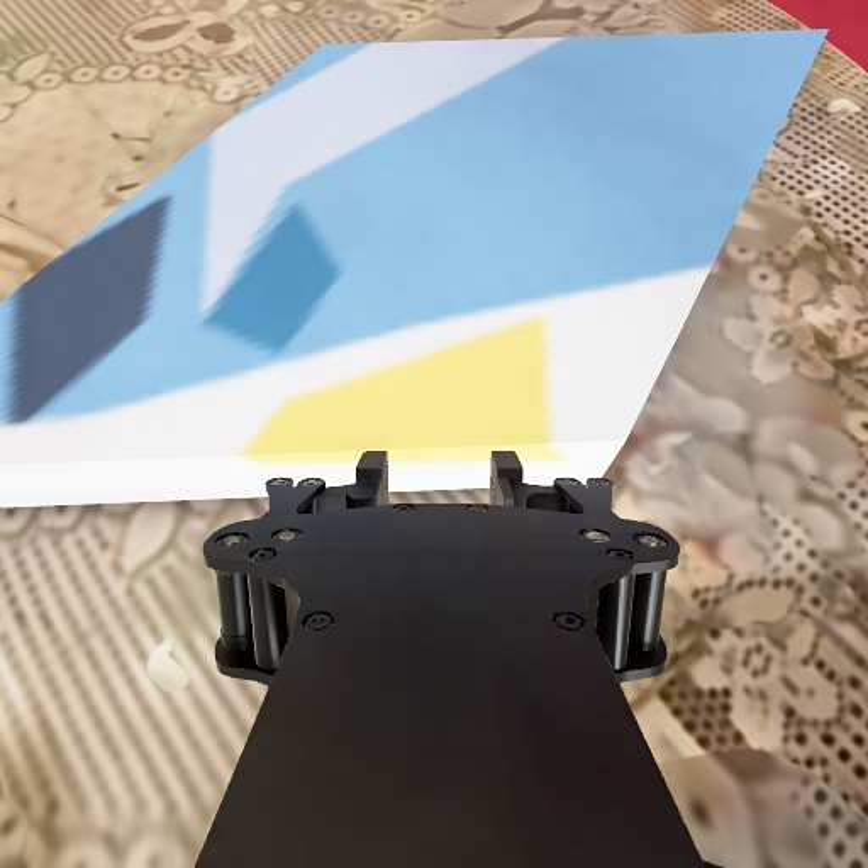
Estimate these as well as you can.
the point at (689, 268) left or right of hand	right
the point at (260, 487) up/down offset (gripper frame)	down 28 millimetres
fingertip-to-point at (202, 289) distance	161 millimetres
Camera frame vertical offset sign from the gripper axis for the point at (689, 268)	up
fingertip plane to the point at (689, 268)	110 millimetres
